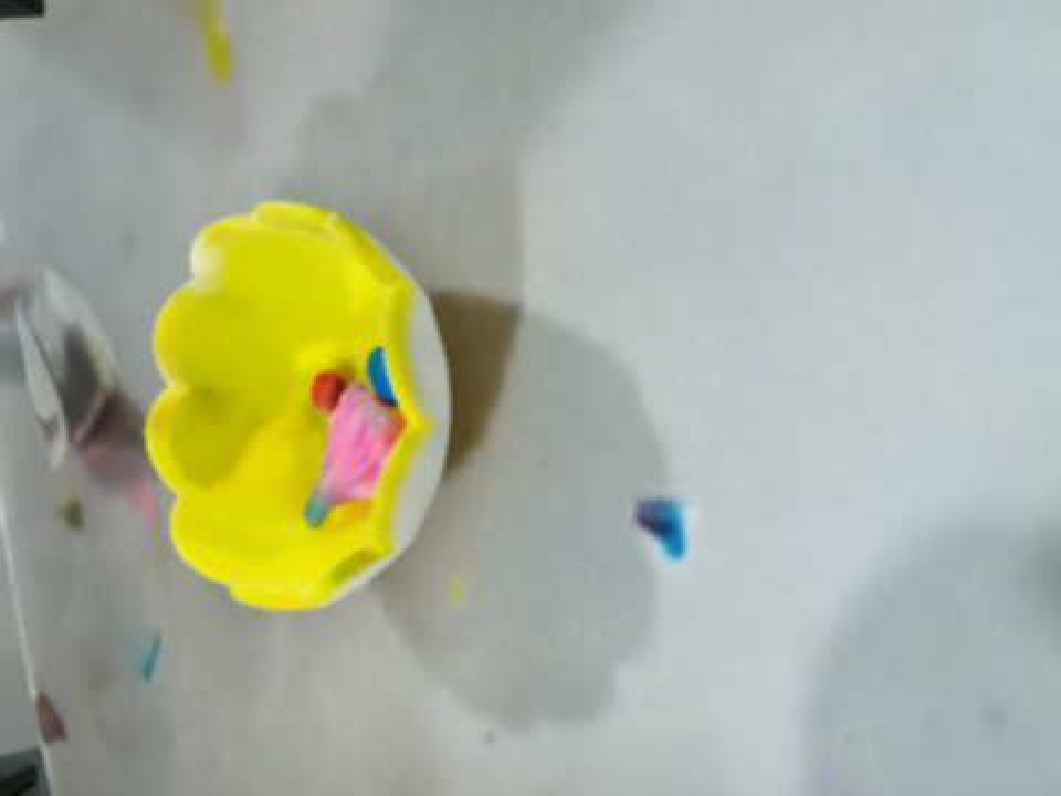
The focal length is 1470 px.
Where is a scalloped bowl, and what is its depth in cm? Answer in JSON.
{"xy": [242, 399], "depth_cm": 22.7}
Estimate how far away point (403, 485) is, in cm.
19.2
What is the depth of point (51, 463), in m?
0.266
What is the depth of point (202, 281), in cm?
21.9
